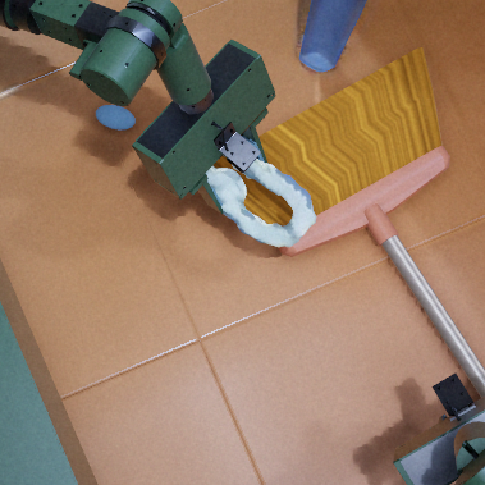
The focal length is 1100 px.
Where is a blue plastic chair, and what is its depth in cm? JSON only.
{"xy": [321, 28], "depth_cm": 136.0}
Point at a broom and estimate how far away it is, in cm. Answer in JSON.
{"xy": [369, 159], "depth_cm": 134.7}
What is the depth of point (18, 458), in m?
1.072
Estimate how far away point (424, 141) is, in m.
1.350
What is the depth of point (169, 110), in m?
1.111
